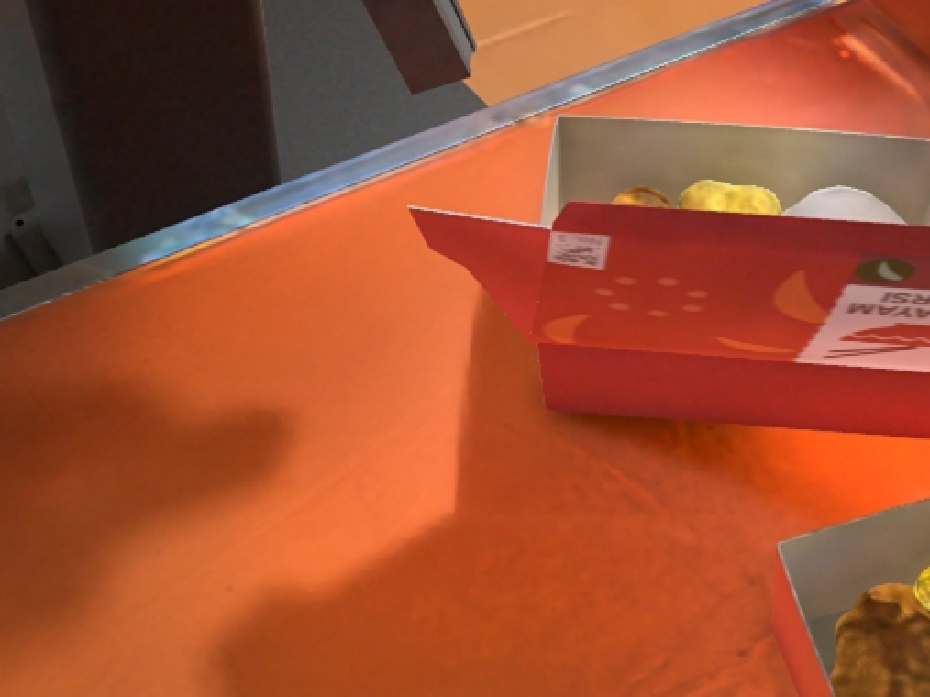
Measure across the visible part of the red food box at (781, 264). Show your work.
Actual size ≈ 12.3 cm
Edges: (769, 426), (792, 126)
Apparent size = √((792 − 769)² + (426 − 126)²) = 301 px
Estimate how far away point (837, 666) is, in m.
0.499
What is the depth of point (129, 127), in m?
0.907
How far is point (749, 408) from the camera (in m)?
0.572
